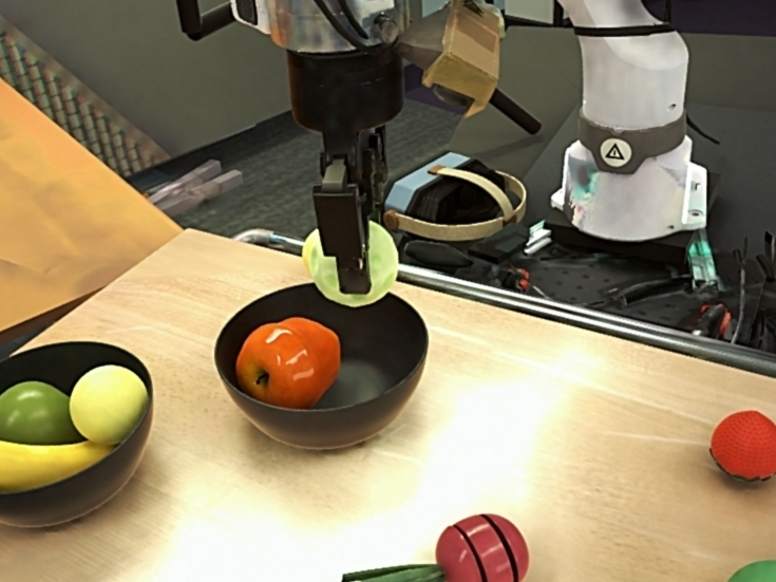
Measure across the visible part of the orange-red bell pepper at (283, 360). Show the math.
Physical size ≈ 8.0 cm
Edge pixels: (242, 347), (335, 377)
Size in pixels = √((335 − 242)² + (377 − 347)²) = 98 px
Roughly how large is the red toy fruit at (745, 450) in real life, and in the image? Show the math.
Physical size ≈ 4.7 cm
Edge pixels: (724, 472), (773, 423)
Size in pixels = √((773 − 724)² + (472 − 423)²) = 69 px
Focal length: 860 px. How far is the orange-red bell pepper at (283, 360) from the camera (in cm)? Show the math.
Distance from the camera = focal length × physical size / size in pixels = 860 × 8.0 / 98 = 70.2 cm
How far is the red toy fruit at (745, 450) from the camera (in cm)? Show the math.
Distance from the camera = focal length × physical size / size in pixels = 860 × 4.7 / 69 = 58.6 cm
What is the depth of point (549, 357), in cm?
73.3
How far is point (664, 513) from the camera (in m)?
0.581
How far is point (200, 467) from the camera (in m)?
0.672
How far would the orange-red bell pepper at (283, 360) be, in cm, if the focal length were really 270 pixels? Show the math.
Distance from the camera = focal length × physical size / size in pixels = 270 × 8.0 / 98 = 22.0 cm
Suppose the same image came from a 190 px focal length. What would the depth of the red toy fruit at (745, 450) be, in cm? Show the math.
Distance from the camera = focal length × physical size / size in pixels = 190 × 4.7 / 69 = 12.9 cm
